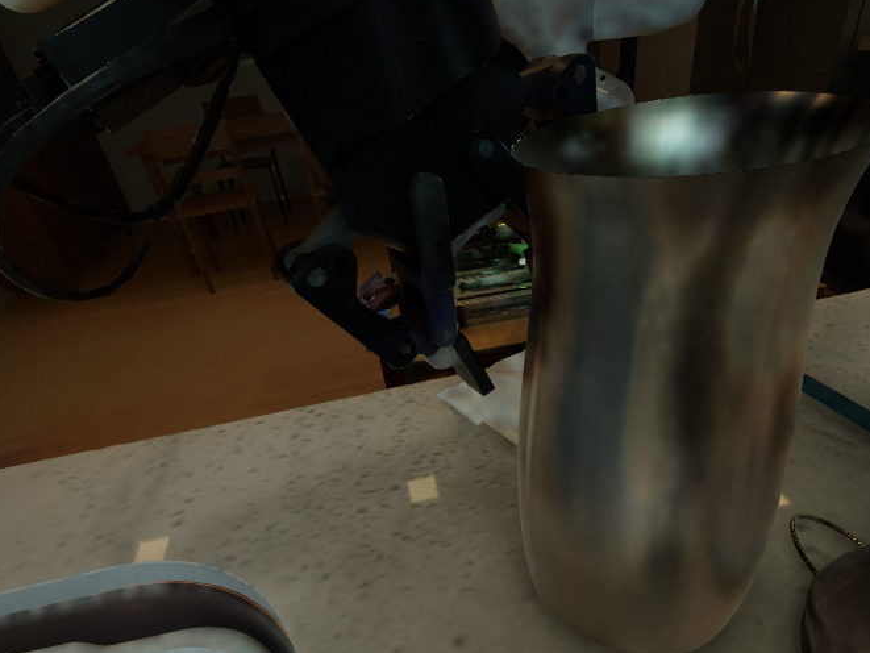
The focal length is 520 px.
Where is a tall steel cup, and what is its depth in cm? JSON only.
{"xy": [729, 253], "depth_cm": 9.9}
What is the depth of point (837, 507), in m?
0.224
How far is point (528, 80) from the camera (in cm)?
19.2
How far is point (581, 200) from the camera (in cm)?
10.2
